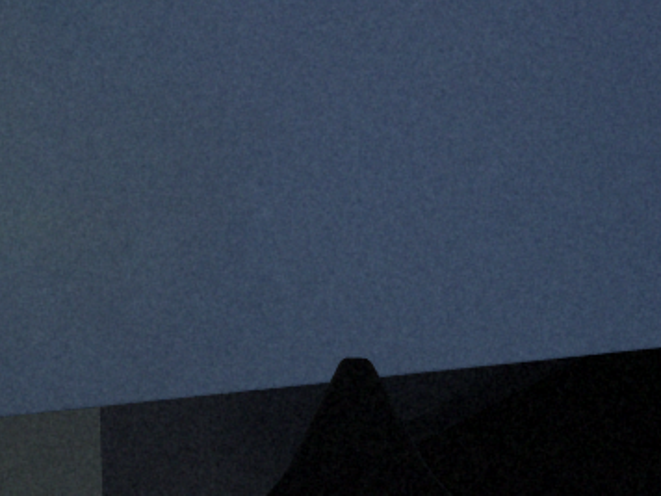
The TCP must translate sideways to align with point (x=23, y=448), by 215 mm left.
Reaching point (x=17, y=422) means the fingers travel 216 mm left, 251 mm down and 224 mm forward.
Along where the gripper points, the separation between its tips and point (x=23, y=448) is 218 mm.
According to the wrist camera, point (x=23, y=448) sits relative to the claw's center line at 269 mm down.
